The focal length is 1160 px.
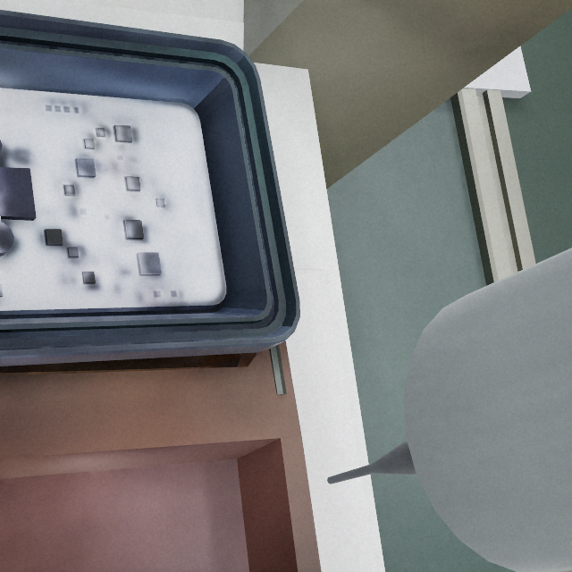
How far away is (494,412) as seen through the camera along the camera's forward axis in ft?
0.540

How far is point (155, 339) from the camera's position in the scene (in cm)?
34.7

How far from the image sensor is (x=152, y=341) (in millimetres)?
346

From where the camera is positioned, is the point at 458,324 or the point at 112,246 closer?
the point at 458,324

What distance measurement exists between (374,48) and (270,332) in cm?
21.5

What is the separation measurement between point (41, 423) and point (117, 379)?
0.028 metres

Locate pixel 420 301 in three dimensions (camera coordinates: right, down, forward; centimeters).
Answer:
(8.7, 1.0, 75.0)

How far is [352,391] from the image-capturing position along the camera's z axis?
507 mm

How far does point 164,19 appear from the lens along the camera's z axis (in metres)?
0.515

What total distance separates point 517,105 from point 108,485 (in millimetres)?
567

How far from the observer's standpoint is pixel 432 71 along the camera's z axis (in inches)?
22.53

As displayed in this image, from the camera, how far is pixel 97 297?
1.162ft

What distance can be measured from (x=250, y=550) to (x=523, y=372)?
0.790ft

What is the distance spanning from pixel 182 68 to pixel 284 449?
12.9cm

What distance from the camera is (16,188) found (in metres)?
0.347

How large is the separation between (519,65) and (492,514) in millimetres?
715

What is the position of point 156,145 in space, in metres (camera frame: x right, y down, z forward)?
(-0.042, -0.046, 0.381)

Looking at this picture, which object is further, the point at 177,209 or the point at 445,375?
the point at 177,209

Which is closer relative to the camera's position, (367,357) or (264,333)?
(264,333)

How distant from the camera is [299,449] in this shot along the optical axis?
38.1 cm

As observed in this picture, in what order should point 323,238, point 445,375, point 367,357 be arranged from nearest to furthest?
point 445,375 → point 323,238 → point 367,357

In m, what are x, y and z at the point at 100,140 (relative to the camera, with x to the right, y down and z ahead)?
(-0.059, -0.046, 0.370)

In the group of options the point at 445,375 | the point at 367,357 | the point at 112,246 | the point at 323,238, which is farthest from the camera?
the point at 367,357
